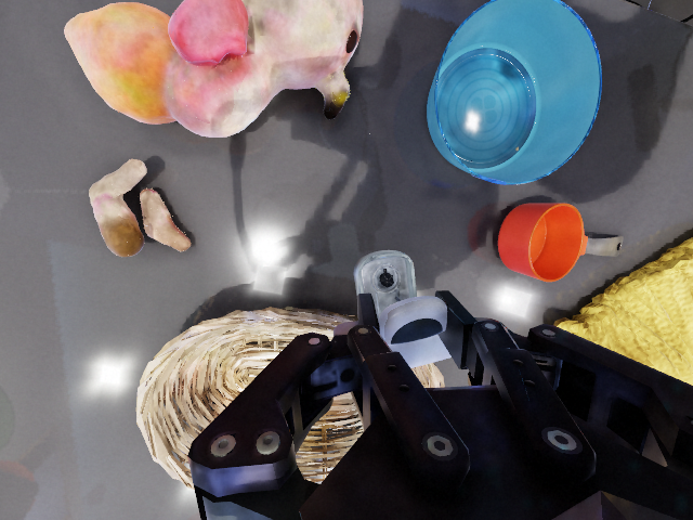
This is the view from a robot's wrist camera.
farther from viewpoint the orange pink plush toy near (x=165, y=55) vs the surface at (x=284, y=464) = orange pink plush toy near (x=165, y=55)
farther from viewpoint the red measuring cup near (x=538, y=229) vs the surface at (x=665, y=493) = red measuring cup near (x=538, y=229)
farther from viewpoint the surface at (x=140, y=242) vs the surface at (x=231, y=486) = surface at (x=140, y=242)
